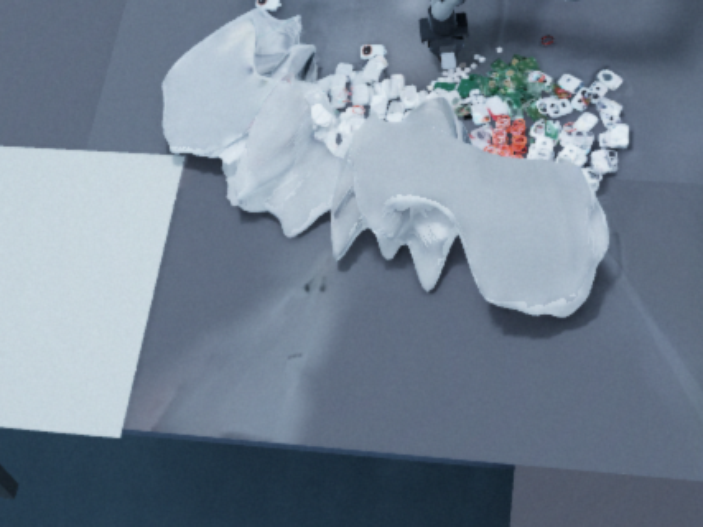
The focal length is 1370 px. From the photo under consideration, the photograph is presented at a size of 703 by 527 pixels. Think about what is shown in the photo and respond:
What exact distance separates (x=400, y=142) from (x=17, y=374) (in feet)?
2.983

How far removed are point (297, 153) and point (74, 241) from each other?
524mm

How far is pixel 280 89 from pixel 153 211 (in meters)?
0.393

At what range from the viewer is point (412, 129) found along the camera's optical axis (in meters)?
2.687

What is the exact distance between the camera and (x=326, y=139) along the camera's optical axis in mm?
2958

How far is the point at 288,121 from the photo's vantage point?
2768 millimetres

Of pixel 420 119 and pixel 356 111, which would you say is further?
pixel 356 111

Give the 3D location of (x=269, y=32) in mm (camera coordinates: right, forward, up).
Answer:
(-181, 3008, 510)

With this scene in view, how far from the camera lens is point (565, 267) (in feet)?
8.575

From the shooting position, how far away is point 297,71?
2.990 m

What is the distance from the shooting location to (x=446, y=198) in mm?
2633

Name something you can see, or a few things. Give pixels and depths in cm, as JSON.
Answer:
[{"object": "white sheet", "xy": [25, 312], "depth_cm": 284.0}, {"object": "white bag", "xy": [216, 84], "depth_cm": 289.6}]

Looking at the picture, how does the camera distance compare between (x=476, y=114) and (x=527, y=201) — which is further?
(x=476, y=114)

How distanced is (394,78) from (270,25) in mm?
297

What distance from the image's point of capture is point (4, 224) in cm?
295.4

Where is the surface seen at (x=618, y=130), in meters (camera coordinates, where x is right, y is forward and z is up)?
(0.557, 2.864, 0.277)

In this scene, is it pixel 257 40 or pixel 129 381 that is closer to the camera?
pixel 129 381

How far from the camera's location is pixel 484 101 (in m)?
2.969
